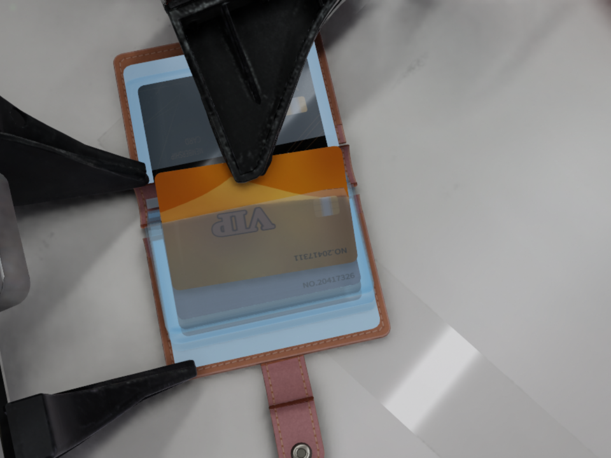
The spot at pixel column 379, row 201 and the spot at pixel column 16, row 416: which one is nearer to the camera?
The spot at pixel column 16, row 416
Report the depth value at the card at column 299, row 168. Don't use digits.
Three hundred ninety-nine millimetres
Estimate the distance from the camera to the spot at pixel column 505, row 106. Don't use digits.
Four hundred thirty-nine millimetres
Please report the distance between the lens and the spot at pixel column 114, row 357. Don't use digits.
Four hundred nine millimetres
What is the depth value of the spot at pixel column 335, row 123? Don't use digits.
Four hundred thirty-four millimetres
